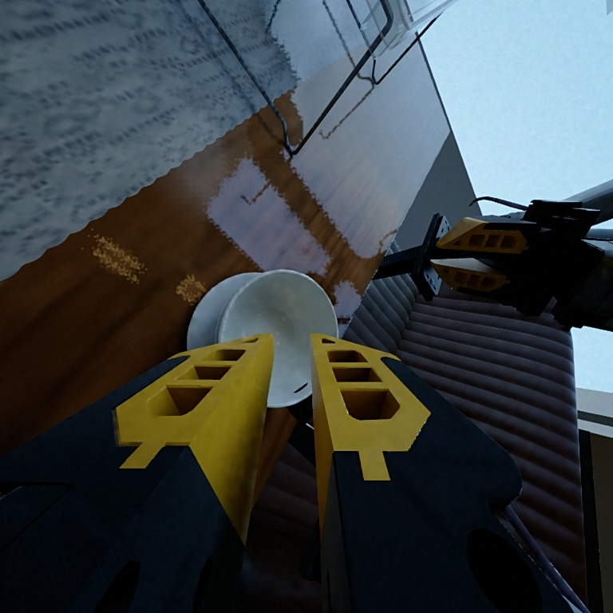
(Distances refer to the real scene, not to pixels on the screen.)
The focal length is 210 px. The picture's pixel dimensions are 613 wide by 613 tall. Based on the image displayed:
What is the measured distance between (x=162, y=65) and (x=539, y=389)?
118.8 centimetres

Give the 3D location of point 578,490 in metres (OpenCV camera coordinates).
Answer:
(0.768, 0.520, 0.583)

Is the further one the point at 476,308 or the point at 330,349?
the point at 476,308

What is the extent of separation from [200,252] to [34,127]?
0.120 meters

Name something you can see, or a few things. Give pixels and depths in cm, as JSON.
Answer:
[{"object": "clear acrylic stand", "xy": [392, 20], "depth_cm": 13.8}]

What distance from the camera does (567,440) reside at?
2.091 ft

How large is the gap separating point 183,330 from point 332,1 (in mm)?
542

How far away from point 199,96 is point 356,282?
0.270 metres

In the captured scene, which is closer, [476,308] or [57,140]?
[57,140]

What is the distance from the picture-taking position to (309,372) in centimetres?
19.0

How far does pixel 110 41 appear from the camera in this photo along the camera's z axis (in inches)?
6.40

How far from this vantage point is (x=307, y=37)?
28.8 cm

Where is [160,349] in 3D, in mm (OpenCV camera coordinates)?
(-119, 35, 168)

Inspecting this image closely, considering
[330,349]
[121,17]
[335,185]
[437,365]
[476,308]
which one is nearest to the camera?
[330,349]

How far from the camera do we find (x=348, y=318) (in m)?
0.299

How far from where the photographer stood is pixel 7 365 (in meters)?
0.124

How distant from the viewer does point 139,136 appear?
0.169 metres

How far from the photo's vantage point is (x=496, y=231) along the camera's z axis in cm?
18.3
